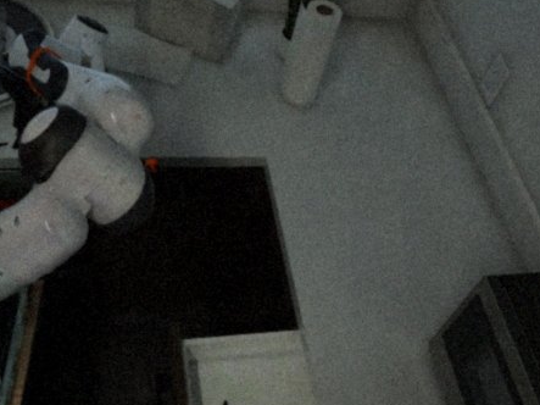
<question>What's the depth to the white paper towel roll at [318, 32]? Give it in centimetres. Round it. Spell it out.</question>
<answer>one hundred sixty-two centimetres</answer>
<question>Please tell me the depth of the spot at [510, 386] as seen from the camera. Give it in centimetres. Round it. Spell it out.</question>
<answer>one hundred thirteen centimetres</answer>
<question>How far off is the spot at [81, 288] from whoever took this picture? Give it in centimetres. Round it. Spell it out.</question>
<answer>two hundred five centimetres</answer>
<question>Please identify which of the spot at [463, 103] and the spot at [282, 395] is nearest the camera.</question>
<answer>the spot at [282, 395]</answer>
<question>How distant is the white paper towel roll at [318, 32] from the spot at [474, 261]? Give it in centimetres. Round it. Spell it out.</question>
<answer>sixty-seven centimetres</answer>
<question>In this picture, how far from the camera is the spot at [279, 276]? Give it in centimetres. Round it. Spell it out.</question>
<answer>one hundred sixty centimetres</answer>
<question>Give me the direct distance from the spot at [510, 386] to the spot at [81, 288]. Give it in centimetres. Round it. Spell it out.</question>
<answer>one hundred thirty-five centimetres</answer>
